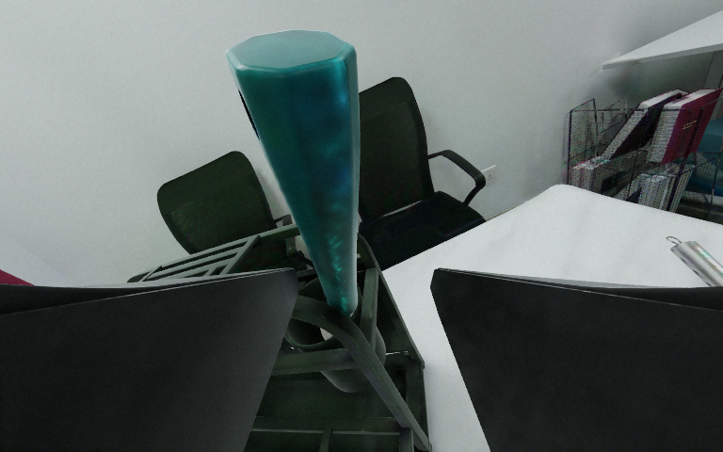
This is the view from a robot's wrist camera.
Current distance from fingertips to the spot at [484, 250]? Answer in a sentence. The distance from the fingertips to the spot at [484, 250] is 43.7 cm.
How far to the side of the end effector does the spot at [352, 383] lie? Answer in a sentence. To line the gripper up with the spot at [352, 383], it needs to move 0.9 cm left.
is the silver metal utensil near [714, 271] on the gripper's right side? yes
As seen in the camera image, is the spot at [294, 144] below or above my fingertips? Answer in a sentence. In the camera image, the spot at [294, 144] is above the fingertips.
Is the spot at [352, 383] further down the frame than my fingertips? Yes.
